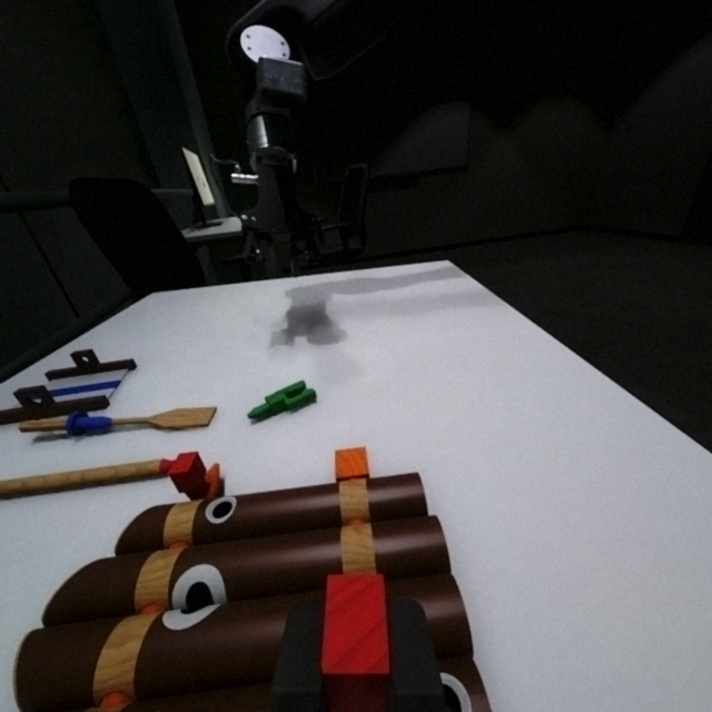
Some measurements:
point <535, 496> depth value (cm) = 20.2
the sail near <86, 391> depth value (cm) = 36.8
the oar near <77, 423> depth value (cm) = 29.4
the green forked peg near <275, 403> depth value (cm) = 29.4
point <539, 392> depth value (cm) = 29.3
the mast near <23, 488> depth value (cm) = 23.9
